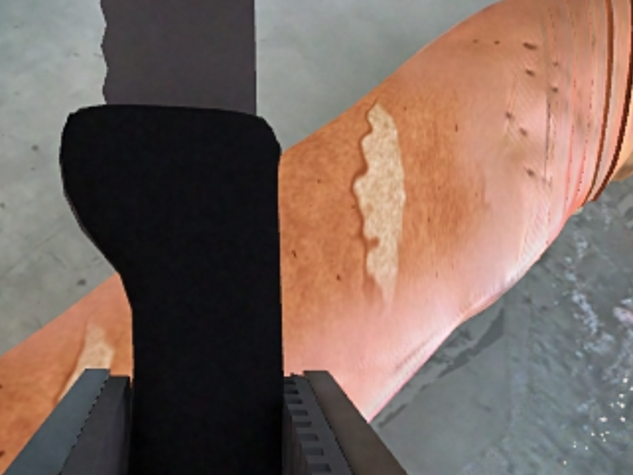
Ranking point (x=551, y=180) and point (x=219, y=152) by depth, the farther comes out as point (x=551, y=180).
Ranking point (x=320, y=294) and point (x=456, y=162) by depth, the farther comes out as point (x=456, y=162).
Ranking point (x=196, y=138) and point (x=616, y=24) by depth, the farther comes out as point (x=616, y=24).
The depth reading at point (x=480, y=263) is 29.0 cm.
